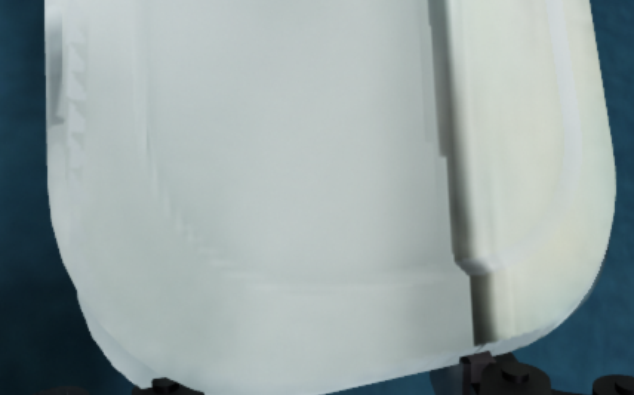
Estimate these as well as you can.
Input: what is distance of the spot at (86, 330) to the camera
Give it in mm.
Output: 240 millimeters
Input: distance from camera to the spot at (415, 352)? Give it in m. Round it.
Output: 0.11 meters
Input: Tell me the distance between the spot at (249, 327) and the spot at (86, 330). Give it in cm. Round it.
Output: 16 centimeters
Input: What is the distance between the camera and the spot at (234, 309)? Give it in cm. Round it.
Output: 10 centimeters
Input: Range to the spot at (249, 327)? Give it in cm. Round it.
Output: 10 centimeters
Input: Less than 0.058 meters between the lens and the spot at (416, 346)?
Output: no
